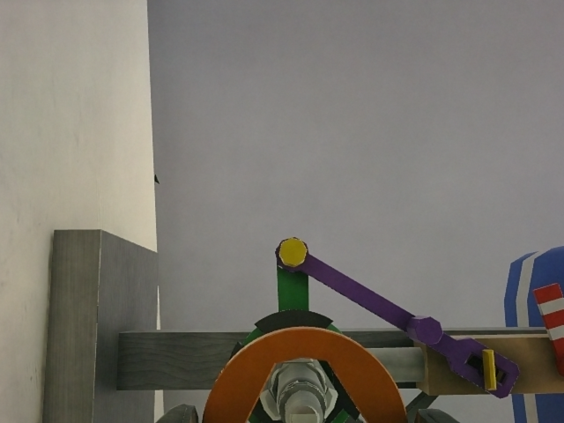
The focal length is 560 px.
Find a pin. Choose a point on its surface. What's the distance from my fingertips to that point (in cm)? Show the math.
Where the fingertips would meet: pixel (304, 400), depth ≈ 12.6 cm
Pin: pixel (296, 249), depth ≈ 28.3 cm
Ahead = object depth - fingertip depth = 28.3 - 12.6 = 15.7 cm
Right of the fingertips ≈ 0.2 cm
Down from the fingertips ≈ -2.3 cm
Distance = √(ahead² + right² + down²) = √(15.7² + 0.2² + (-2.3)²) = 15.9 cm
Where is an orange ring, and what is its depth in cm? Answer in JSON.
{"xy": [357, 363], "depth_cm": 13.1}
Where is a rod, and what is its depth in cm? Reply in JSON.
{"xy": [328, 275], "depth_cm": 30.2}
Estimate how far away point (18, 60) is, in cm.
27.6
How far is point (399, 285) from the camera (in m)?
0.607
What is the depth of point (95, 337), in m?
0.301
